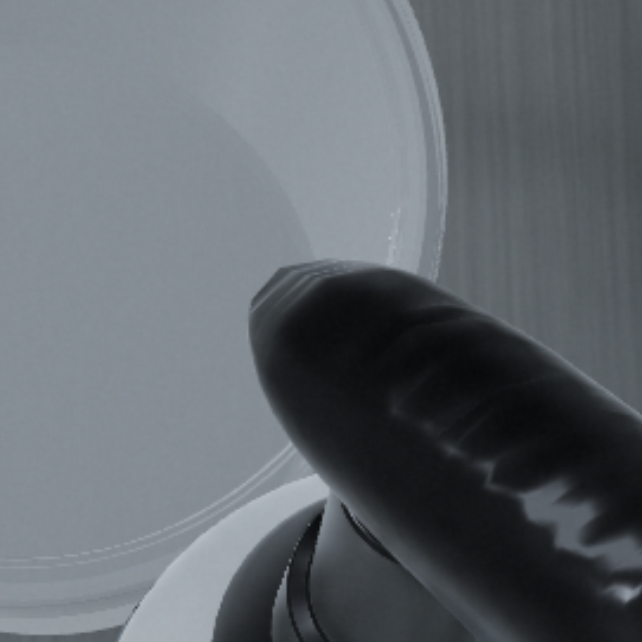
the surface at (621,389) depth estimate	72.2 cm
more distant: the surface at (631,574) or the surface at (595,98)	the surface at (595,98)
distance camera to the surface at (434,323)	42.5 cm
